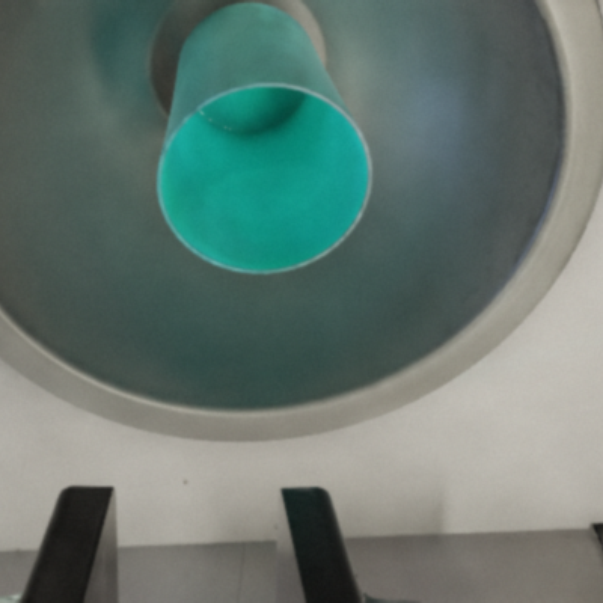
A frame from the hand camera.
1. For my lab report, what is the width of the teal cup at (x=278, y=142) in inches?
1.8 in
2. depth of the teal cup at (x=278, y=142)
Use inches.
12.1 in
